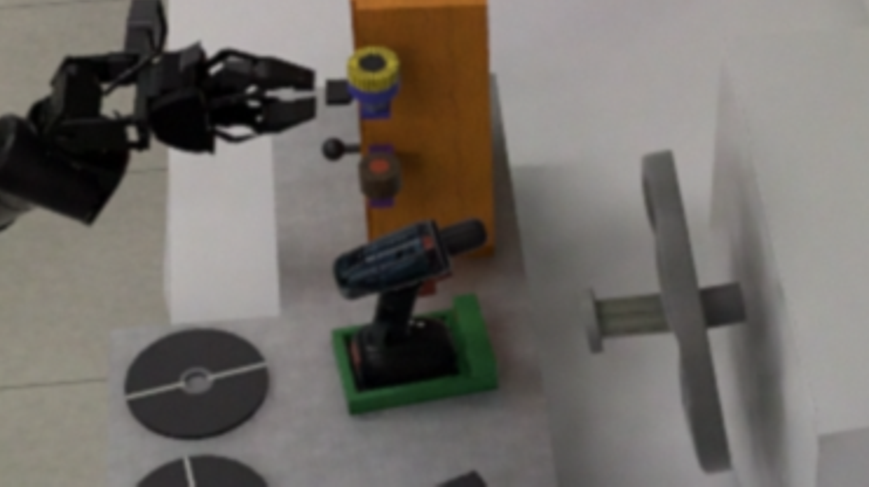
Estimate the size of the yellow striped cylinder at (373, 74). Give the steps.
Real span ≈ 6.0 cm
Opposite edges: (373, 46), (373, 111)
Span in the image = 111 - 46 = 65 px
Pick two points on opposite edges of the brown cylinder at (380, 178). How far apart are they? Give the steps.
Real span ≈ 4.7 cm
Opposite edges: (380, 152), (380, 200)
Span in the image = 200 - 152 = 48 px
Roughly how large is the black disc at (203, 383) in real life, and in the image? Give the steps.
Real span ≈ 14.1 cm
Opposite edges: (124, 383), (269, 383)
Span in the image = 269 - 124 = 145 px
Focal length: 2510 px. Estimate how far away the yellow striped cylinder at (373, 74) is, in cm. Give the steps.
Distance from the camera = focal length · real span / span in the image = 2510 · 6.0 / 65 = 231.7 cm
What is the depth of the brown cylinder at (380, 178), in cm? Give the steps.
Distance from the camera = focal length · real span / span in the image = 2510 · 4.7 / 48 = 245.8 cm
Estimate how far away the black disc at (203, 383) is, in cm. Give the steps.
Distance from the camera = focal length · real span / span in the image = 2510 · 14.1 / 145 = 244.1 cm
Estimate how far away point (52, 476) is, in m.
3.622
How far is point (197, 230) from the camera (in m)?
2.814
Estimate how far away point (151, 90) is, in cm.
238.9
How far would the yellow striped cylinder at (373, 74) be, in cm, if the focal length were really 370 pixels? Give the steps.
Distance from the camera = focal length · real span / span in the image = 370 · 6.0 / 65 = 34.2 cm
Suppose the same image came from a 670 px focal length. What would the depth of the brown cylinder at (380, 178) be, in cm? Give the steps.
Distance from the camera = focal length · real span / span in the image = 670 · 4.7 / 48 = 65.6 cm
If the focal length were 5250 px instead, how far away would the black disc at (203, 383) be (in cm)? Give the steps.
Distance from the camera = focal length · real span / span in the image = 5250 · 14.1 / 145 = 510.5 cm
